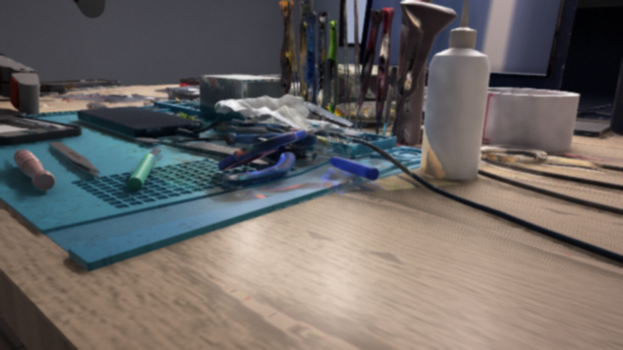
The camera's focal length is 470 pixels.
(1) please estimate depth for the white squeeze bottle at pixel <455, 115>
Reply in plain English.
Solution: It's about 12.9 in away.
(2) The white squeeze bottle at pixel <455, 115> is how far from the surface at <311, 40>? Reply in plain English.
Solution: Roughly 8.4 in.
(3) Estimate the distance between the camera and the surface at <528, 76>. Reply in plain English.
Solution: Somewhere near 29.4 in.
(4) Is the surface at <223, 325> farther from the camera than the surface at <497, 60>, or is it the other way around? Reply in plain English.
Solution: The surface at <497, 60>.
(5) In this picture, how far from the camera is the surface at <229, 240>? Reply in plain English.
Solution: Depth: 9.0 in.
(6) In this picture, how far from the camera is the surface at <297, 314>? Reply in plain English.
Solution: Around 6.5 in.
